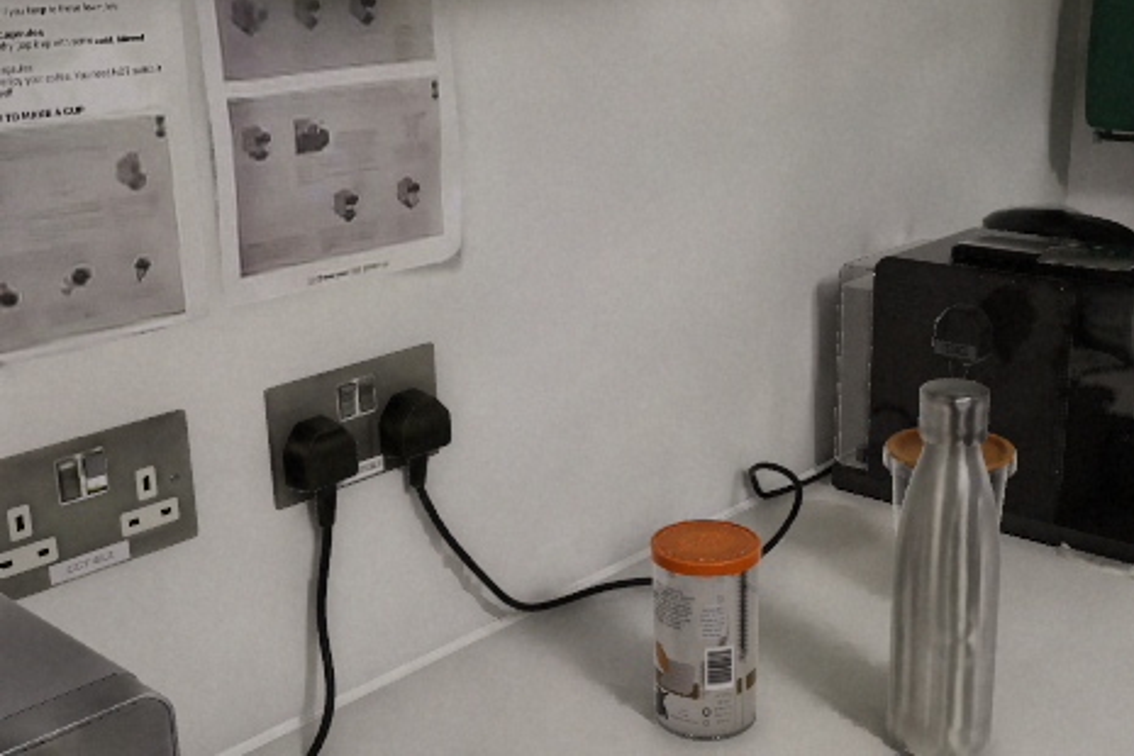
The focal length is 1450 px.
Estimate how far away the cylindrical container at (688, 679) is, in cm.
98.0
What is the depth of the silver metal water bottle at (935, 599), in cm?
92.1
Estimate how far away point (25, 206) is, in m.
0.808
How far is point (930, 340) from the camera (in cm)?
132.2
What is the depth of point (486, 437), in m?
1.115
